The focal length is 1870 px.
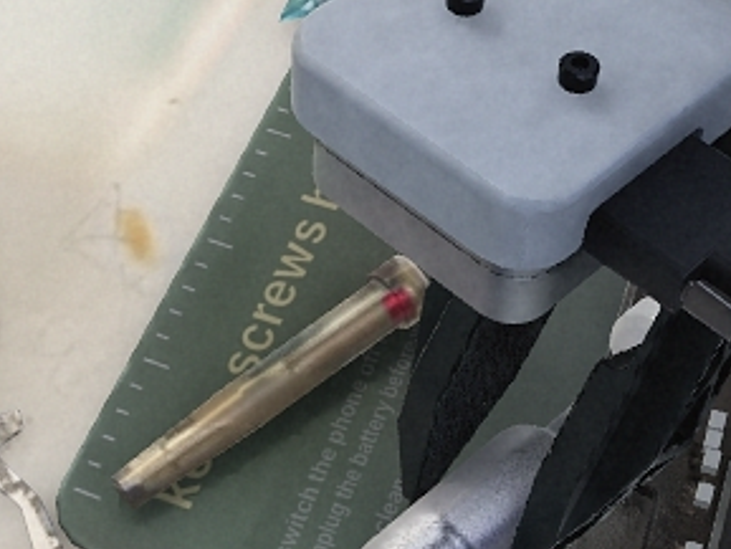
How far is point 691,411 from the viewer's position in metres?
0.324

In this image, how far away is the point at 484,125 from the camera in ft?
0.788

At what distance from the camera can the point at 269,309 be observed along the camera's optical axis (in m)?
0.458

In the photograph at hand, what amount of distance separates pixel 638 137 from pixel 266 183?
248 mm

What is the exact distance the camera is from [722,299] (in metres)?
0.235

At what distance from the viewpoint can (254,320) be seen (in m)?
0.456

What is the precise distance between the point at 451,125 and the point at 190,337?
222 mm

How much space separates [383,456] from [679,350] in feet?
0.442

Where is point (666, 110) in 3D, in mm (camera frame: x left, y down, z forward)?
(-39, -21, 243)

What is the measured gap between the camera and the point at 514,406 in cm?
44.1

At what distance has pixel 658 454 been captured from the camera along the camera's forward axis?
1.038 feet

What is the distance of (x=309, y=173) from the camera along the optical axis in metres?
0.483

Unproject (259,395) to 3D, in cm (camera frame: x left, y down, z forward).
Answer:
(2.4, 2.8, 42.9)

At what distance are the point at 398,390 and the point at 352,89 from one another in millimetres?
207

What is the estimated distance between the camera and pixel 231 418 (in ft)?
1.400

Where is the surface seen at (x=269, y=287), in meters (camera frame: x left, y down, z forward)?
(0.024, 0.003, 0.462)
